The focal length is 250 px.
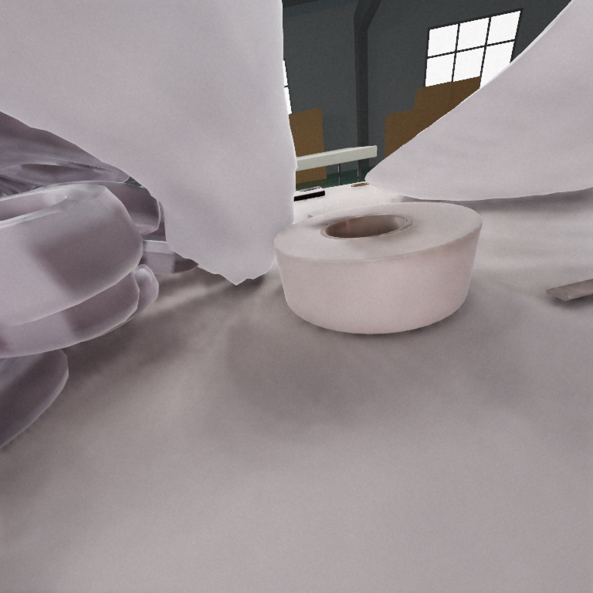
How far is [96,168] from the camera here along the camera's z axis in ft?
0.614

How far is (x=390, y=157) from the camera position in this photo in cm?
26.7

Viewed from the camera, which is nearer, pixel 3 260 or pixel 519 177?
pixel 3 260

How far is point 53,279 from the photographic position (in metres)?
0.079

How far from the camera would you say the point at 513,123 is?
7.38 inches

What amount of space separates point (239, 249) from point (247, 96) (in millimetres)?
92

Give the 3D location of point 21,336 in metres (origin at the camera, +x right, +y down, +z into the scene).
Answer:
(-0.117, 0.017, 0.105)

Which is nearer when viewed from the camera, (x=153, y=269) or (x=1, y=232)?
(x=1, y=232)

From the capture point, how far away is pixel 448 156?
235 mm

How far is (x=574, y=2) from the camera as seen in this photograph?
0.141 metres

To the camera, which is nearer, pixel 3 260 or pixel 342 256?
pixel 3 260

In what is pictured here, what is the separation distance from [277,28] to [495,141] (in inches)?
7.45

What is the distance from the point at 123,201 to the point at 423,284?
201 millimetres

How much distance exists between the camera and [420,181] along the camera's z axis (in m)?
0.287

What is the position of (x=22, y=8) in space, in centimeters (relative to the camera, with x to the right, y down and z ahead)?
(-6.7, -7.0, 6.0)

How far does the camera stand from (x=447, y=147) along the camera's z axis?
0.744 feet

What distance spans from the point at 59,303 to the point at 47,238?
22mm
